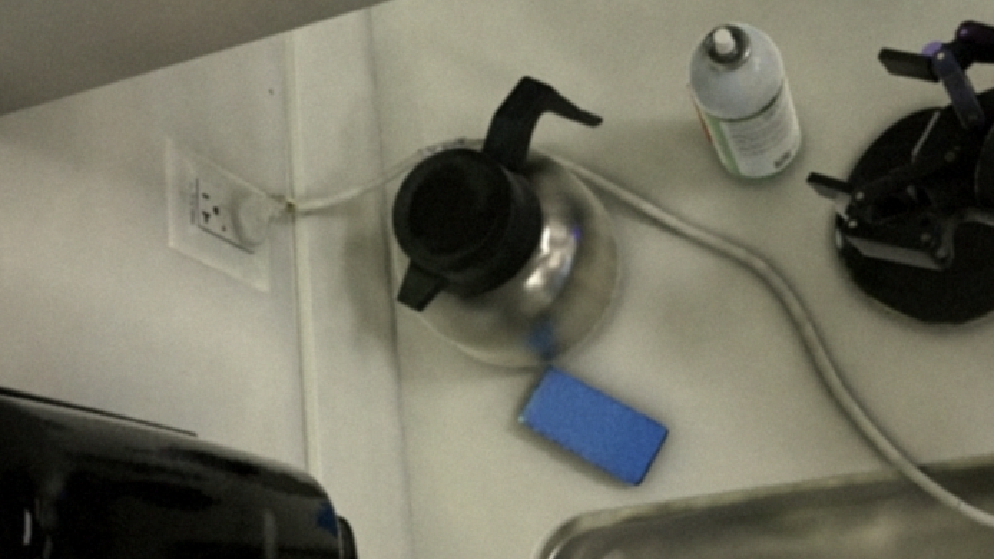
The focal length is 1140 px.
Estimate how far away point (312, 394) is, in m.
0.818
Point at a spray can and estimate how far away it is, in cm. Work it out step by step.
Location: (721, 75)
Edge pixels: (700, 117), (789, 88)
Size in pixels = √((789 - 700)² + (117 - 88)²) = 94 px
Physical size ≈ 6.5 cm
Distance from the camera = focal length × physical size / size in pixels = 1140 × 6.5 / 94 = 78.8 cm
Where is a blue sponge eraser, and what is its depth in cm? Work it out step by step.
Location: (615, 439)
Edge pixels: (532, 391), (654, 459)
Size in pixels = √((654 - 532)² + (459 - 391)²) = 140 px
Physical size ≈ 10.8 cm
Distance from the camera = focal length × physical size / size in pixels = 1140 × 10.8 / 140 = 87.9 cm
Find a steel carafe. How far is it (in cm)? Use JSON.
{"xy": [542, 258], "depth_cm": 81.5}
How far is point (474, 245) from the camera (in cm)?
78.6
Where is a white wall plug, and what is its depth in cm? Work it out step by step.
Location: (251, 209)
Edge pixels: (259, 199), (259, 245)
Size in pixels = 245 - 199 = 46 px
Physical size ≈ 3.3 cm
Distance from the camera = focal length × physical size / size in pixels = 1140 × 3.3 / 46 = 81.8 cm
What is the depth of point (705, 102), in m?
0.777
